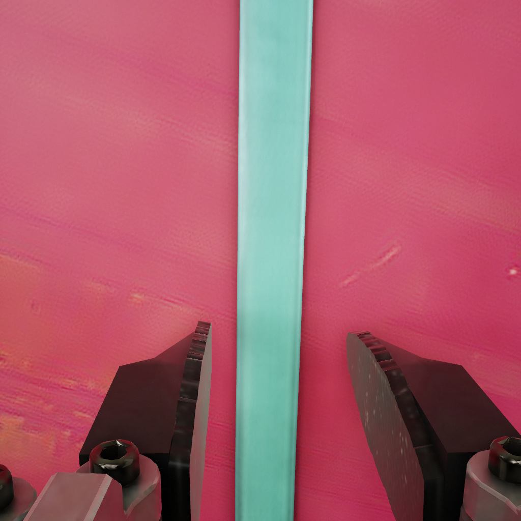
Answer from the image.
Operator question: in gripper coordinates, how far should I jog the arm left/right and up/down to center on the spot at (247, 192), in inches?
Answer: Move the gripper 0.3 in left and 1.3 in up.
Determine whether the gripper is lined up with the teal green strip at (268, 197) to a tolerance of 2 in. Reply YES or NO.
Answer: YES
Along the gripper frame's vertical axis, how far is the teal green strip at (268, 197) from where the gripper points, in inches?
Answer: You'd move 1.2 in up.
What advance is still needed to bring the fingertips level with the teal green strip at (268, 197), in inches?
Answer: Something like 0.6 in.
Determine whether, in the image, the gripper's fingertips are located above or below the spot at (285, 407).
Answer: The gripper's fingertips appear above the spot at (285, 407) in the image.
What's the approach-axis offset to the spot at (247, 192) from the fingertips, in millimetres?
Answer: 14 mm along the approach axis.
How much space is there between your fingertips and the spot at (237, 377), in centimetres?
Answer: My estimate: 2.3 cm.
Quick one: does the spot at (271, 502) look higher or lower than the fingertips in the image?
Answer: The spot at (271, 502) is lower in the image.
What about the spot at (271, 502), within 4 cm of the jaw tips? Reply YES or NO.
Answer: NO
